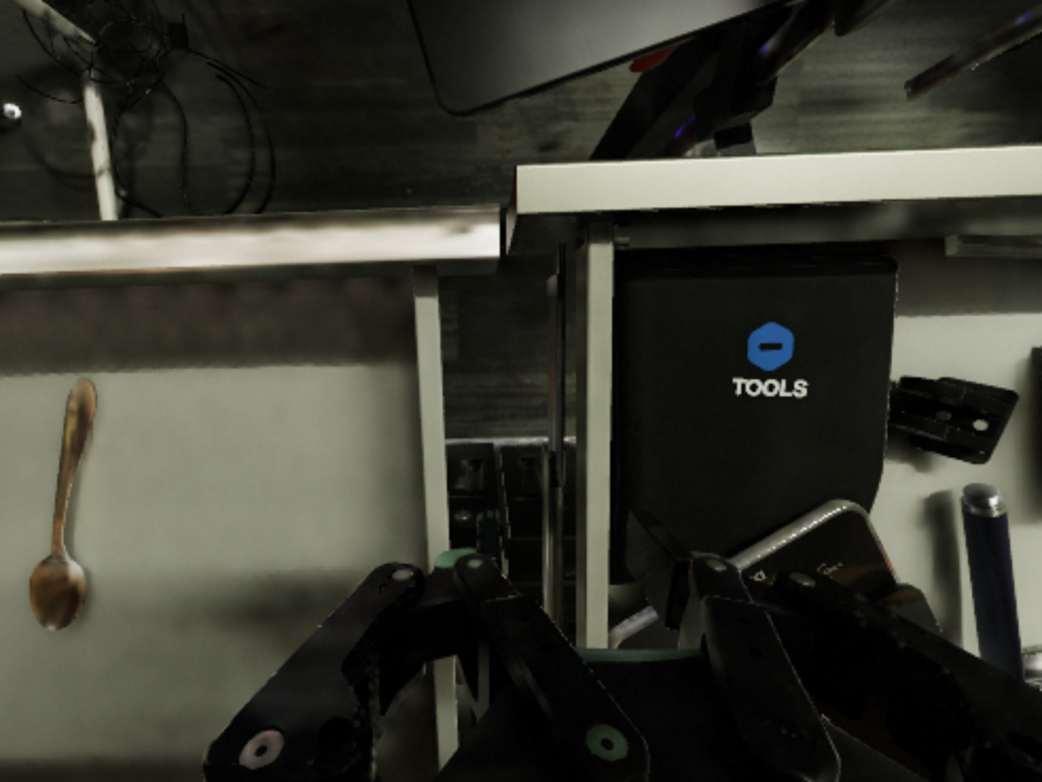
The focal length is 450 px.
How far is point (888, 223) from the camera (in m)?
0.200
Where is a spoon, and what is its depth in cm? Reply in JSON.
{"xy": [49, 594], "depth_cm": 27.5}
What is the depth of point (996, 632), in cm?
24.8
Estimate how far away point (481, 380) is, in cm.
104.3
